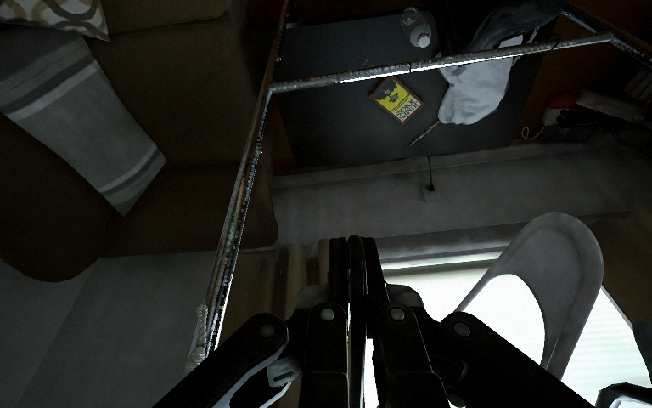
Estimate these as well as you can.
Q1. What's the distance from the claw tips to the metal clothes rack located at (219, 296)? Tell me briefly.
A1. 247 mm away.

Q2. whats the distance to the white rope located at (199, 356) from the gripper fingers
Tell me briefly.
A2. About 216 mm from the white rope located at (199, 356).

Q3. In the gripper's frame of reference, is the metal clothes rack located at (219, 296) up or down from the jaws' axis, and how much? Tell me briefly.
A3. It's 169 mm down in the gripper's frame.

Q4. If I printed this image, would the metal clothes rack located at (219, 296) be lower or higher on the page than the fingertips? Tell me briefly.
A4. The metal clothes rack located at (219, 296) is lower in the image.

